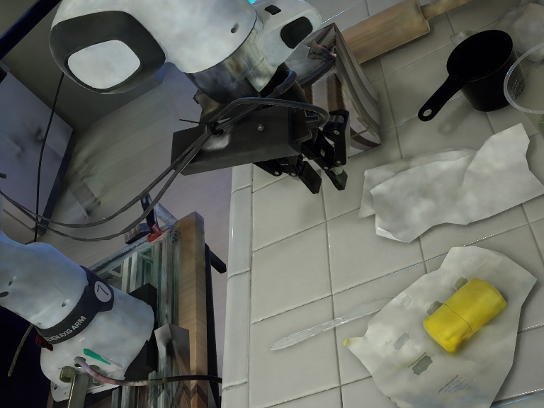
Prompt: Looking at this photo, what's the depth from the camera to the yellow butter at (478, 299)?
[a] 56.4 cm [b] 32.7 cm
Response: [a] 56.4 cm

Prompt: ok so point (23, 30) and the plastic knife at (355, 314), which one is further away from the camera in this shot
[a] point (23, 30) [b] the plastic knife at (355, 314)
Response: [a] point (23, 30)

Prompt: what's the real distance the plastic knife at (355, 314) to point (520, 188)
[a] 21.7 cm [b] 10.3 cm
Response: [a] 21.7 cm

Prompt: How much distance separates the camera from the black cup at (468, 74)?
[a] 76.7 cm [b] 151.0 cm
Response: [a] 76.7 cm

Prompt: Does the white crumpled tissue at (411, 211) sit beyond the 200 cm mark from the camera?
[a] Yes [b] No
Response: [b] No

